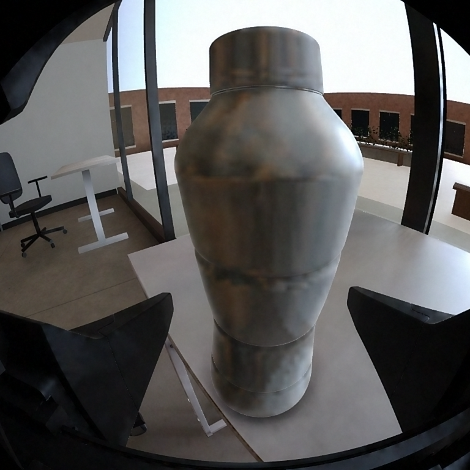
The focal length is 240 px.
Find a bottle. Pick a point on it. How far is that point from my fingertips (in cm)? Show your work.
Where the fingertips would meet: pixel (262, 303), depth ≈ 10.8 cm
Bottle: pixel (249, 177), depth ≈ 5.3 cm
Forward = object depth − fingertip depth = 5.3 − 10.8 = -5.5 cm
Right of the fingertips ≈ -1.0 cm
Down from the fingertips ≈ -4.5 cm
Total distance = √(forward² + right² + down²) = √((-5.5)² + (-1.0)² + (-4.5)²) = 7.2 cm
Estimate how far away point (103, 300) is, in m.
1.290
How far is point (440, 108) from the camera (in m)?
0.238
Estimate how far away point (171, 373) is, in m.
0.864
